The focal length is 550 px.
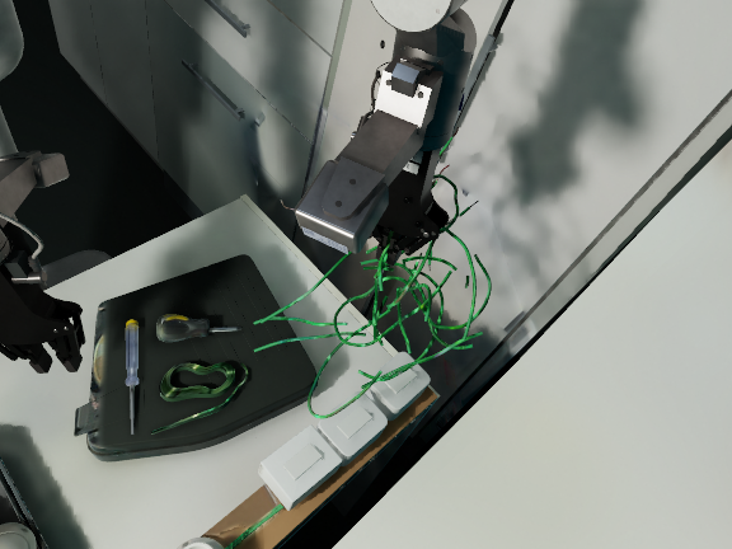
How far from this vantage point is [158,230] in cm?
173.1

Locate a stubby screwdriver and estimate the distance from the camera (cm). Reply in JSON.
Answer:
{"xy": [169, 322], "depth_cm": 66.4}

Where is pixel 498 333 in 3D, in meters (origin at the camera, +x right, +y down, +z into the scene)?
(0.235, 0.104, 0.956)

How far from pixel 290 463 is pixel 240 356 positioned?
0.485 ft

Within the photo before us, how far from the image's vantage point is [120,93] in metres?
1.693

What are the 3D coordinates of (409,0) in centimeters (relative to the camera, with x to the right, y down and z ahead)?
(2.7, -16.6, 33.2)

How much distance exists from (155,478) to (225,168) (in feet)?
3.024

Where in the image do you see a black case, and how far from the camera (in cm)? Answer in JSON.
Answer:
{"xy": [104, 427], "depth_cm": 61.2}

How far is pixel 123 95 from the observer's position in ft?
5.512

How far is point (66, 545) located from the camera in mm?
589

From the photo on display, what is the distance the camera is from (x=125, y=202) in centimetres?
176.6

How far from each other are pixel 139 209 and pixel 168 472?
50.74 inches

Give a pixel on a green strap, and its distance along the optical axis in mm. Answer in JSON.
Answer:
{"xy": [168, 388], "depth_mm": 639}

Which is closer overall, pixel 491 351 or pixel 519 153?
pixel 519 153

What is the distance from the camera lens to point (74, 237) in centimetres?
165.8

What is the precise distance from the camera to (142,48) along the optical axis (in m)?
1.436

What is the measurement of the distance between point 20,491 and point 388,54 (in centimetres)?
71.9

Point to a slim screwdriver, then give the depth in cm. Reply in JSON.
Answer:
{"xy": [130, 359], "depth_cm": 64.9}

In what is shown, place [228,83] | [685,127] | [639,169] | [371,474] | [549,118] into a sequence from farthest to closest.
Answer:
[228,83] > [371,474] > [549,118] > [639,169] > [685,127]

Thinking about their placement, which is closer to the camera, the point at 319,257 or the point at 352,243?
the point at 352,243

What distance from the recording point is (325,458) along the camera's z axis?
63.6cm
